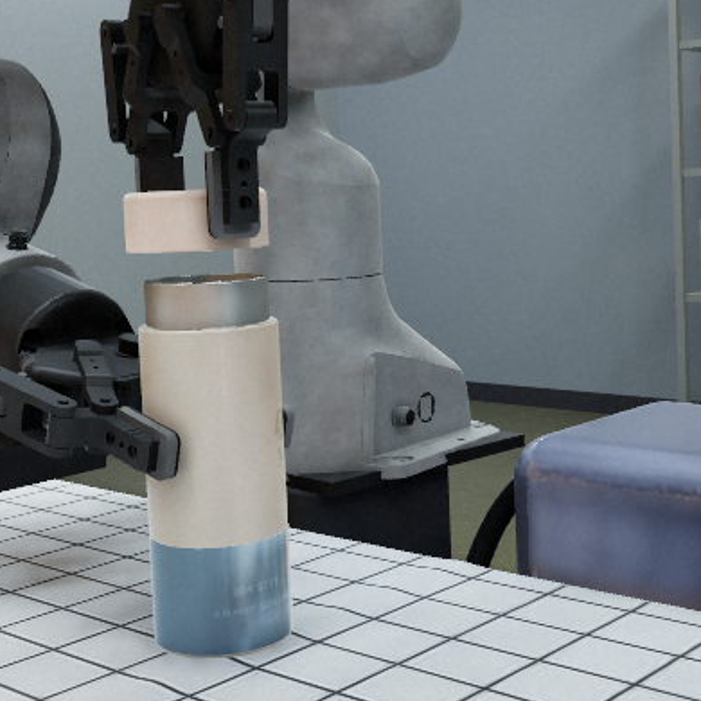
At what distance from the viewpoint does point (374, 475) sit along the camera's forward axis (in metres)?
0.909

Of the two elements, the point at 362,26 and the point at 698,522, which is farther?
the point at 362,26

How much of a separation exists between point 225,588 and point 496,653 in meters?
0.122

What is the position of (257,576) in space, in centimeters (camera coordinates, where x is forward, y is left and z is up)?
(58.4, 4.1, -10.0)

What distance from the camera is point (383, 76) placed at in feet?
2.941

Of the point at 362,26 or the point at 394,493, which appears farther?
the point at 394,493

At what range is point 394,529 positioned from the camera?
37.29 inches

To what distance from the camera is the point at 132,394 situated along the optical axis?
632 millimetres

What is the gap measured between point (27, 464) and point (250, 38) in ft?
0.958

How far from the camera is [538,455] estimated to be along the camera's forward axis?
2.890 ft

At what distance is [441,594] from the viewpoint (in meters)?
0.659

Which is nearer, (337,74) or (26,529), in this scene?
(26,529)

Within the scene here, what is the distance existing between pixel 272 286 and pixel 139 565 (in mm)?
253

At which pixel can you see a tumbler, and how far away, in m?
[247,536], 0.580 m

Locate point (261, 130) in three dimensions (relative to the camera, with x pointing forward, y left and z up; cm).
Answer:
(53.1, 3.7, 9.1)

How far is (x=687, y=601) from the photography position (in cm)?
80.7

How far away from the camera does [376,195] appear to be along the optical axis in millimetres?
942

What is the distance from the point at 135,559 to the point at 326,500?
0.606 ft
